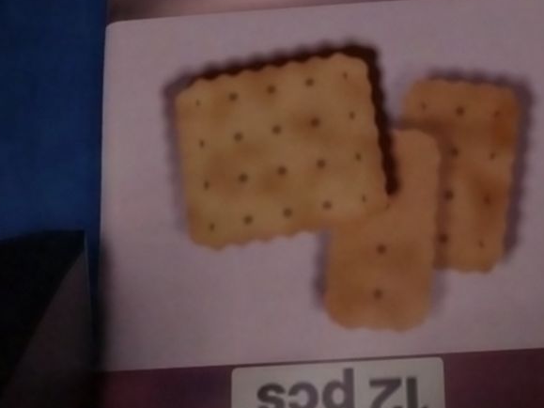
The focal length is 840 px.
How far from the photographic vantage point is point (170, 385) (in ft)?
0.271

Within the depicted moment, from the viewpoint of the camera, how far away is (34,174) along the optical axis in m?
0.105

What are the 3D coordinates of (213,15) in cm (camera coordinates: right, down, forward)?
(-0.6, -2.0, 9.0)

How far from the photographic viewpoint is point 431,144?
8.5 cm

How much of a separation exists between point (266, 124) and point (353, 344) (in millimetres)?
24

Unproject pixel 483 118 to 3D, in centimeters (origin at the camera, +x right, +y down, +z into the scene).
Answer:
(2.1, -0.9, 8.5)

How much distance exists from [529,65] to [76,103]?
2.24 inches

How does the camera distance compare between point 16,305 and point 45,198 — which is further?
point 45,198

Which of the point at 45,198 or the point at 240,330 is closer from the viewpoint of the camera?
the point at 240,330

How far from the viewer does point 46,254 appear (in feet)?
0.259

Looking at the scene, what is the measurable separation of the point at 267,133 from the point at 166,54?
14 mm

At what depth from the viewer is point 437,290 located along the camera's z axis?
0.082 m

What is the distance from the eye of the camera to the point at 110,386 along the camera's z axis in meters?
0.083

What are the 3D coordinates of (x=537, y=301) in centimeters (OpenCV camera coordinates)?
(2.6, 0.9, 8.1)

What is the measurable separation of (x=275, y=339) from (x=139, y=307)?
14 millimetres

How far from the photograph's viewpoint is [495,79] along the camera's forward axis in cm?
8.6

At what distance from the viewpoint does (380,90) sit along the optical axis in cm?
8.6

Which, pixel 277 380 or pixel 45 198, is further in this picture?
pixel 45 198

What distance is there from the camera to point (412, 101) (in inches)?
3.38
